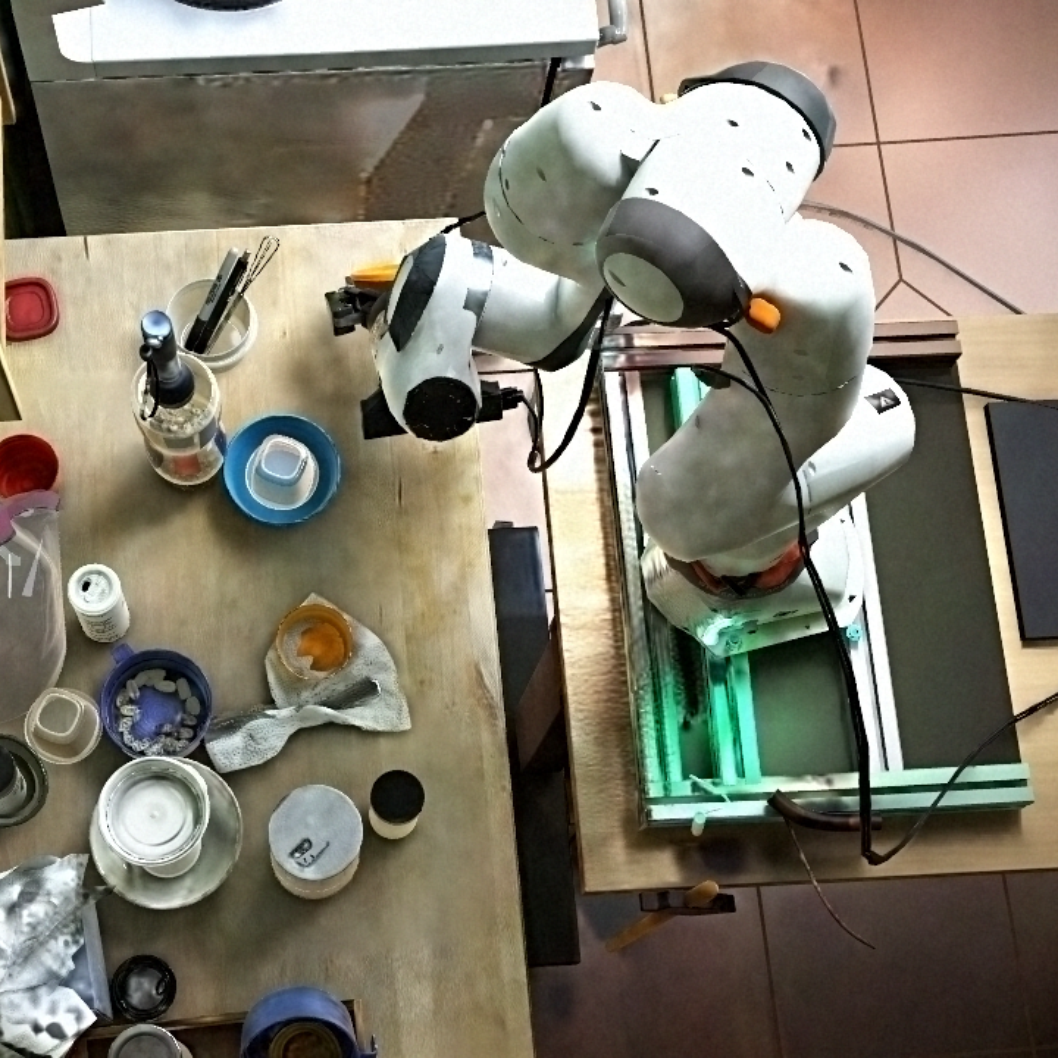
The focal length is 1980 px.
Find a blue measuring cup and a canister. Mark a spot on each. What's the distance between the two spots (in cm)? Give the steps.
Blue measuring cup: pixel (125, 664), depth ≈ 190.9 cm
Canister: pixel (300, 842), depth ≈ 176.7 cm
Offset in the image plane ≈ 23.2 cm
Depth offset = 190.9 - 176.7 = 14.2 cm
Total distance = √(offset in the image plane² + depth offset²) = √(23.2² + 14.2²) = 27.2 cm
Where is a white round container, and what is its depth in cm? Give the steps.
Position in the image: (134, 814)
Edges: (96, 811), (210, 811)
Span in the image = 210 - 96 = 114 px
True span ≈ 9.6 cm
Depth = focal length × true span / span in the image = 1980 × 9.6 / 114 = 166.7 cm
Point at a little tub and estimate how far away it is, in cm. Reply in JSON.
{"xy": [66, 733], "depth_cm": 186.0}
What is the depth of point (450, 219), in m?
2.116
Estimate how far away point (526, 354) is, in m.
1.785
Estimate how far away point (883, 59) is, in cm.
324.3
